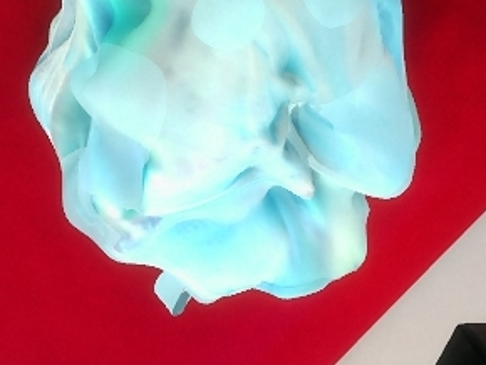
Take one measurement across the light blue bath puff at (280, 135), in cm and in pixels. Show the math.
Physical span ~ 12.9 cm
Edge pixels: (49, 135), (420, 135)
Span in pixels = 420 - 49 = 371 px
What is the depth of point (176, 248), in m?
0.203
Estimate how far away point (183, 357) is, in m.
0.422
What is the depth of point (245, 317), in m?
0.401
